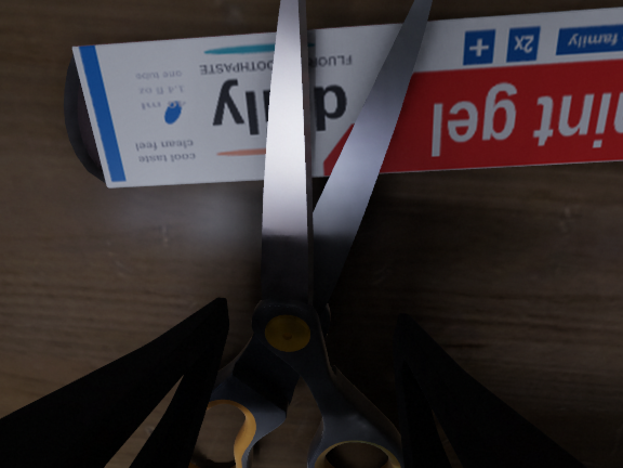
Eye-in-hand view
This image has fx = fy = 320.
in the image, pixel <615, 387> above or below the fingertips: Below.
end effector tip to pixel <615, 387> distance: 5.3 in.
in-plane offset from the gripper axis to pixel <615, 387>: Right: 5.0 in / down: 1.6 in.
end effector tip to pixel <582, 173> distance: 4.1 in.
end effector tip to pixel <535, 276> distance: 3.4 in.
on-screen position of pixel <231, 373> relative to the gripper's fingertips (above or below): Below.
